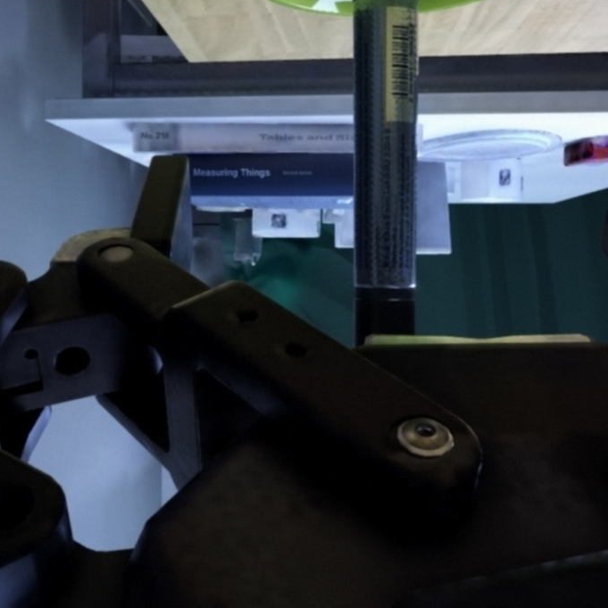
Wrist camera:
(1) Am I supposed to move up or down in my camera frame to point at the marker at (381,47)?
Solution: Shift up, then it points at the marker at (381,47).
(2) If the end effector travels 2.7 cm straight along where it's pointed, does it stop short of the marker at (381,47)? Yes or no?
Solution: Yes.
